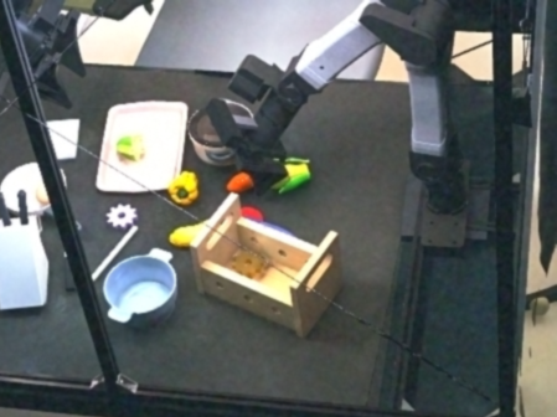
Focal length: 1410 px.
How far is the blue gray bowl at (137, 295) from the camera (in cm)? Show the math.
Physical span ~ 12.4 cm
Edges: (134, 256), (148, 328)
Span in the image = sqrt((148 - 134)**2 + (328 - 256)**2) = 73 px
Depth = focal length * physical span / span in the image = 1410 * 12.4 / 73 = 239.5 cm
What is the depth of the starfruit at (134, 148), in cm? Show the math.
Physical span ~ 5.1 cm
Edges: (118, 150), (145, 147)
Span in the image = sqrt((145 - 118)**2 + (150 - 147)**2) = 27 px
Depth = focal length * physical span / span in the image = 1410 * 5.1 / 27 = 266.3 cm
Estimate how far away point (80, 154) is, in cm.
256.3
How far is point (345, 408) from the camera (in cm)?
212.2
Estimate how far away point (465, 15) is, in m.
2.657
